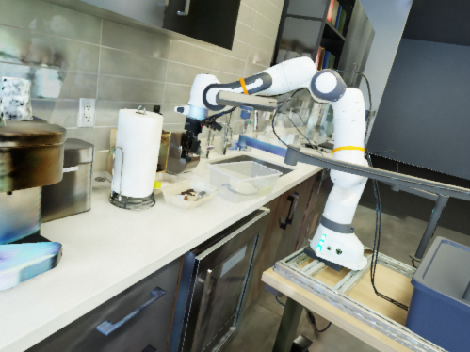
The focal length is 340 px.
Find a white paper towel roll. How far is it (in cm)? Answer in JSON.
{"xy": [137, 130], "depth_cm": 108.7}
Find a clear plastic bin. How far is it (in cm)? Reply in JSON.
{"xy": [258, 180], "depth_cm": 147.6}
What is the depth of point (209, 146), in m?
2.021
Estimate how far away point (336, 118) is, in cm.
122.2
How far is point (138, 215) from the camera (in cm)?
114.4
